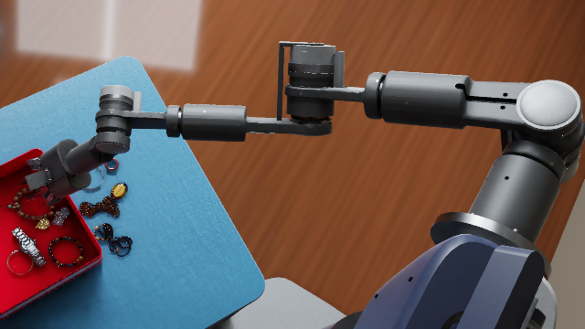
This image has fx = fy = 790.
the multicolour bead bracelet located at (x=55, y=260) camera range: 153 centimetres.
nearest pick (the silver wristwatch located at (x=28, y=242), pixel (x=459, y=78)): Pixel (x=459, y=78).
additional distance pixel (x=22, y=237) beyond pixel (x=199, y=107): 25 centimetres.
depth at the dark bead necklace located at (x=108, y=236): 157 centimetres.
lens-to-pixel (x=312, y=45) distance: 126 centimetres.
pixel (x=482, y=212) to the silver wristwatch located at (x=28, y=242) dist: 89 centimetres.
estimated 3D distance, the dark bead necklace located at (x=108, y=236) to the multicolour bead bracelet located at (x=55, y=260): 11 centimetres.
